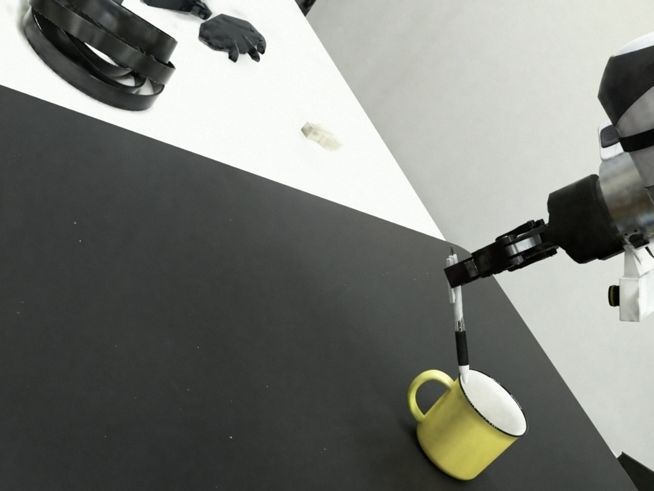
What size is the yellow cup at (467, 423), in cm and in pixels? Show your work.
True span ≈ 11.8 cm
Opposite edges: (424, 371), (496, 457)
Apparent span = √((496 - 424)² + (457 - 371)²) = 112 px
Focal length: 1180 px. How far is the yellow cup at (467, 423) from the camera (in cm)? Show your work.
Depth = focal length · true span / apparent span = 1180 · 11.8 / 112 = 124.3 cm
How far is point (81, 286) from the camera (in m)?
1.12
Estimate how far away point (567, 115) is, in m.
2.56
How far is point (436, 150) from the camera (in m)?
2.77
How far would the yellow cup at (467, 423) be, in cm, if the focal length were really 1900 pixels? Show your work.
Depth = focal length · true span / apparent span = 1900 · 11.8 / 112 = 200.2 cm
